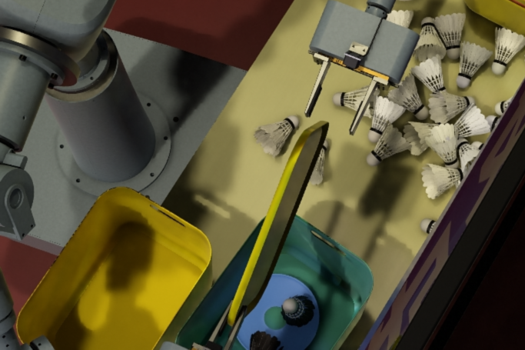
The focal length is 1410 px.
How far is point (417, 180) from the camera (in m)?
2.642
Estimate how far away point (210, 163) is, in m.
2.661
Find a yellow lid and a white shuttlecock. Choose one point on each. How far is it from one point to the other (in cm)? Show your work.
Yellow lid: at (249, 293), depth ≈ 221.1 cm
White shuttlecock: at (464, 102), depth ≈ 265.2 cm
Difference across the image ≈ 50.4 cm
Depth difference = 265.2 - 221.1 = 44.1 cm
Total distance = sqrt(difference across the image^2 + depth difference^2) = sqrt(50.4^2 + 44.1^2) = 67.0 cm
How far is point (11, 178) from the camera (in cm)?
194.2
